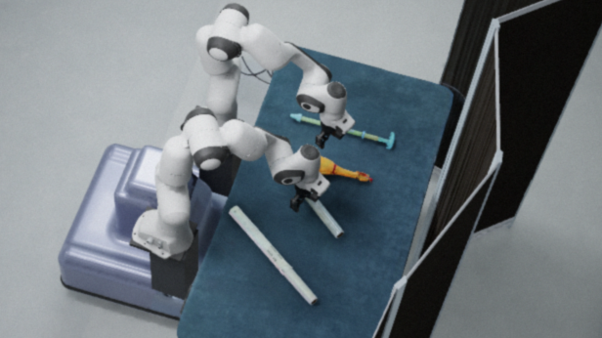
[request] What's the distance to the yellow rubber chicken at (325, 166) from the camera position? Tell me briefly.
[reply] It's roughly 4.64 m from the lens.
[request] what is distance of the spot at pixel (186, 286) to the camera
Tell me briefly.
[reply] The spot at pixel (186, 286) sits about 4.65 m away.
[request] Where along the depth axis is the long white tube at (294, 277), counting from the camera? Tell me briefly.
[reply] I'd estimate 4.39 m.
[request] Which has the lower depth value, the spot at pixel (336, 101) or the spot at pixel (359, 82)? Tell me briefly.
[reply] That would be the spot at pixel (336, 101).
